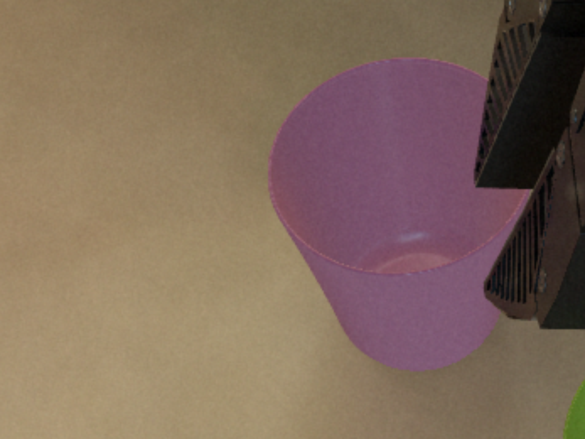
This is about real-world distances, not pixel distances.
dist the spot at [518, 76] to the spot at [543, 19]? Approx. 2.2 centimetres
Is the spot at [577, 211] farther from the camera than the spot at [558, 92], or is it the other way around? The spot at [558, 92]
Determine whether the spot at [506, 152] is located at a distance greater than 60 centimetres from the camera. (Y/N) N
Tell me which of the spot at [521, 279] and the spot at [580, 206] is more distant from the lens. The spot at [521, 279]
What's the distance from my viewpoint to the spot at [518, 76]? Approx. 29.2 centimetres
Tell me how far it is between the spot at [558, 92] and the spot at [580, 206]. Approx. 5.9 centimetres
the depth at the spot at [543, 19]? Approx. 27.3 centimetres
